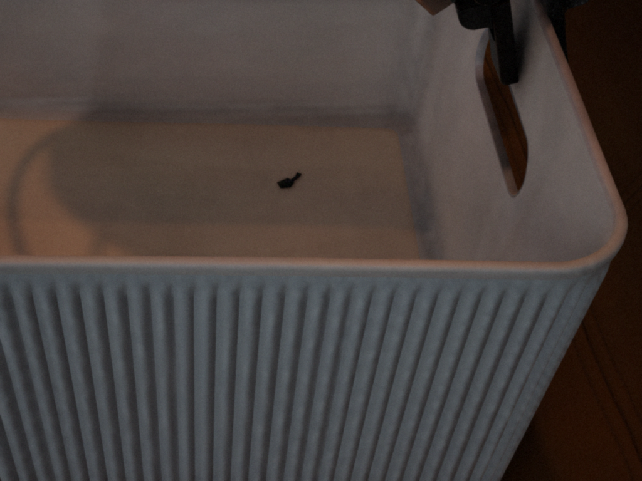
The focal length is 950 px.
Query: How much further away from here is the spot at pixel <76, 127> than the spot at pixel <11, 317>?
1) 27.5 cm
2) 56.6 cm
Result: 1) 27.5 cm
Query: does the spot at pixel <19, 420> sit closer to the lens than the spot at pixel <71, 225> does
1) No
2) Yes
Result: 2) Yes
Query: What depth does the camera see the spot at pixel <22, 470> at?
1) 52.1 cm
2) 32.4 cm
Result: 2) 32.4 cm
